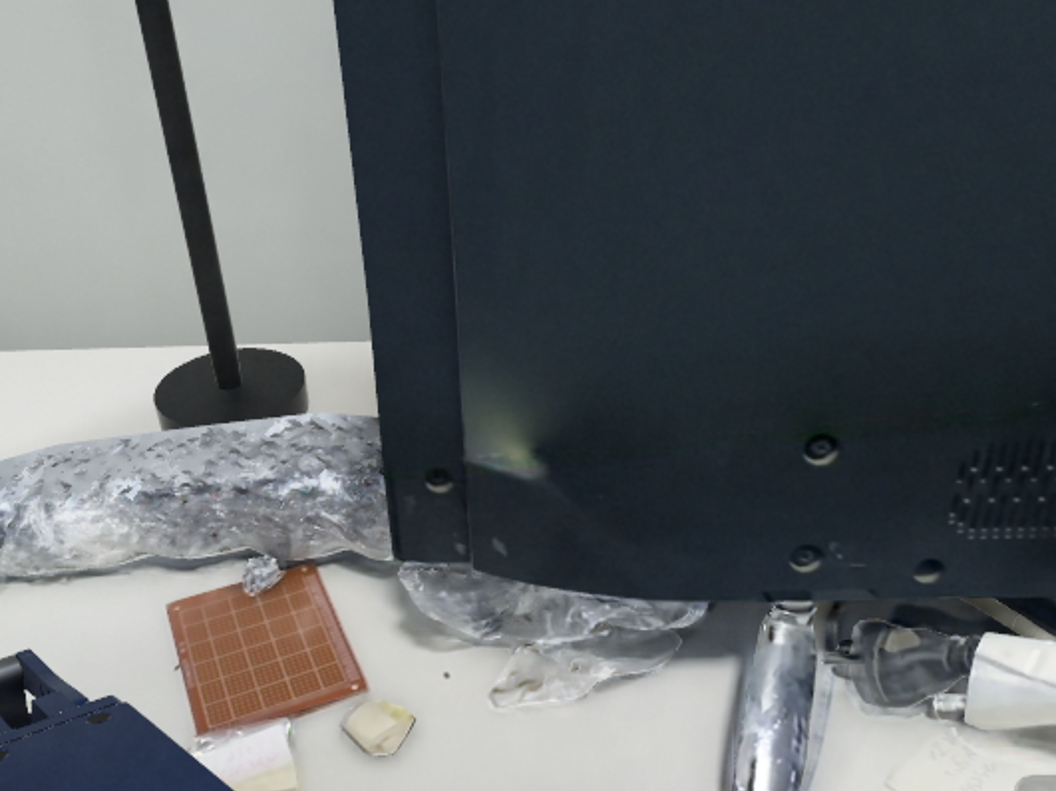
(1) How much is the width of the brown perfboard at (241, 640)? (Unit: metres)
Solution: 0.07 metres
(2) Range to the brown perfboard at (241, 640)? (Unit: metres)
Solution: 0.47 metres
